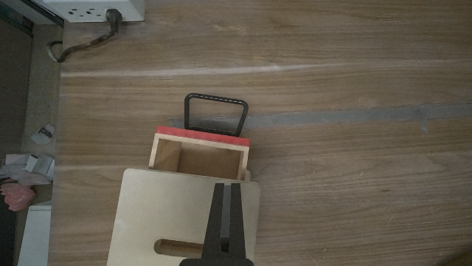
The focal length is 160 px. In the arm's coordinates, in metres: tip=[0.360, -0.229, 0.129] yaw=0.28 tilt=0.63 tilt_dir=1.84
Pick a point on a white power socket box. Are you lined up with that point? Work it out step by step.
White power socket box: pixel (72, 10)
Where the gripper would land, going straight down: (230, 182)
Error right in the image ≈ -0.274 m
Error up in the image ≈ 0.272 m
Image right, in the arm's axes = (cos(yaw), sin(yaw)) = (cos(0.28), sin(0.28)) = (0.961, 0.276)
Image up, in the arm's axes = (-sin(yaw), cos(yaw)) = (-0.276, 0.961)
Move = error right × image right + error up × image up = -0.274 × (0.961, 0.276) + 0.272 × (-0.276, 0.961) = (-0.338, 0.186) m
Goal = tip + move = (0.360, -0.229) + (-0.338, 0.186) = (0.022, -0.043) m
Distance to move = √((-0.338)² + 0.186²) = 0.386 m
Lined up (within 0.02 m)? 0.386 ≥ 0.02, so no
